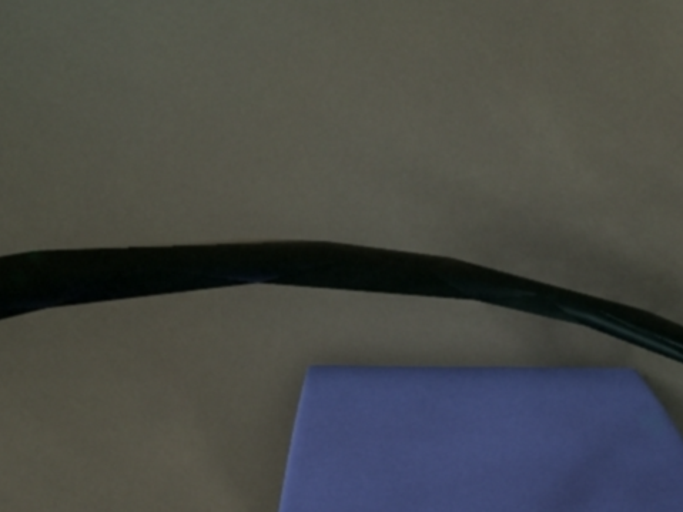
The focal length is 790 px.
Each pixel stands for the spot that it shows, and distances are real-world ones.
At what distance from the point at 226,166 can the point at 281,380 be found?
0.135ft

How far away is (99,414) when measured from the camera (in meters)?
0.153

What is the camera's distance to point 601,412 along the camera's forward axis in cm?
12.8

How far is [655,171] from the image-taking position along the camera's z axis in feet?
0.430

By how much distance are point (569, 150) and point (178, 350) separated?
78 mm

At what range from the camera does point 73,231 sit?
14.1 centimetres

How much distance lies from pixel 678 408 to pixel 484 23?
8.0cm

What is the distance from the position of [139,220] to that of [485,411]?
67 millimetres

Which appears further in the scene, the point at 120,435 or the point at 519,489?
the point at 120,435

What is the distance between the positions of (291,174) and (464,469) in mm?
56

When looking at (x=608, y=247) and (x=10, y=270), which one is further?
(x=608, y=247)

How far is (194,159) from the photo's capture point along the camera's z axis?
13.6 cm

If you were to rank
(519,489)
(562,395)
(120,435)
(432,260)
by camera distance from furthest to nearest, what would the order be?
(120,435)
(562,395)
(519,489)
(432,260)

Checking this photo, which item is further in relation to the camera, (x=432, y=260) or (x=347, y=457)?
(x=347, y=457)

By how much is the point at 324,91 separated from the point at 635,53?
0.167ft

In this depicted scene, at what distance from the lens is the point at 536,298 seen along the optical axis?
9.4 centimetres

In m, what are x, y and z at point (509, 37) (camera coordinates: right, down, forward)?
(0.027, -0.035, 0.125)

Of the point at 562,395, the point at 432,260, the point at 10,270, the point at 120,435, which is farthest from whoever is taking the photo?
the point at 120,435

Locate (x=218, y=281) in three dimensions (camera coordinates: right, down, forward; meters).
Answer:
(-0.011, 0.002, 0.071)

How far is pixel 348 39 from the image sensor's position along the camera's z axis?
127mm

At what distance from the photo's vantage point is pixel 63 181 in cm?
13.8

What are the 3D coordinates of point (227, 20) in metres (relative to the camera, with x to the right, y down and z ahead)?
(-0.018, -0.038, 0.128)

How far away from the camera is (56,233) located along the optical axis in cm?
14.2
